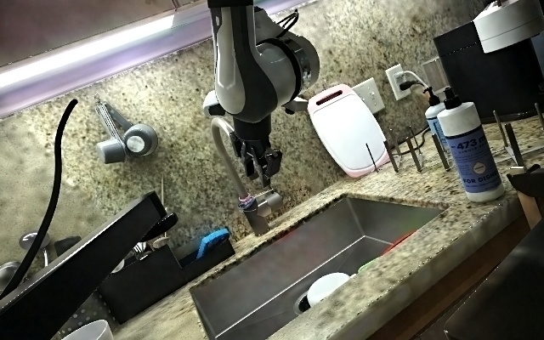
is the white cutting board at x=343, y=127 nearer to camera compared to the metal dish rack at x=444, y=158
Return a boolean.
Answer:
False
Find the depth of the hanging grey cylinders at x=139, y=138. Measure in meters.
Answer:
About 0.887m.
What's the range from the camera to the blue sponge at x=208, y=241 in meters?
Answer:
About 0.911m.
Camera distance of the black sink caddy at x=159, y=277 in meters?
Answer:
About 0.885m.
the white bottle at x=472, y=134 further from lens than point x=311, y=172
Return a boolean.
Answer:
False
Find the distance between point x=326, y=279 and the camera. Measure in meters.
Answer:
About 0.759m.
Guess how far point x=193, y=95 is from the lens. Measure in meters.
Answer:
About 1.004m.
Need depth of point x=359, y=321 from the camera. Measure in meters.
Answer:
About 0.499m.
